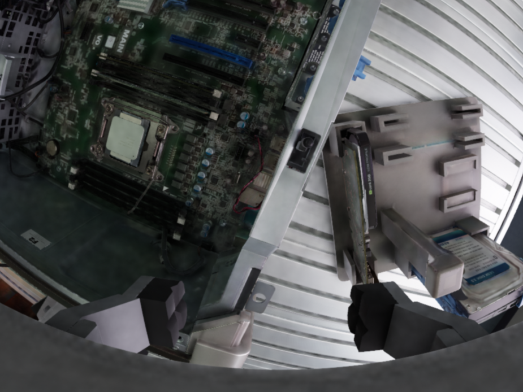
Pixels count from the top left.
**Question:** how far do I still have to push forward to be even with the silver cpu at pixel (x=122, y=122)
Reply in plain English.
**Answer:** About 178 mm, forward only.

**Question:** how far do I still have to push forward to be even with the graphics card at pixel (x=357, y=182)
Reply in plain English.
**Answer:** About 140 mm, forward only.

**Question:** how far do I still have to push forward to be even with the point at (x=277, y=287)
Reply in plain English.
**Answer:** About 240 mm, forward only.

**Question:** how far do I still have to push forward to be even with the point at (x=271, y=314)
Reply in plain English.
**Answer:** About 247 mm, forward only.

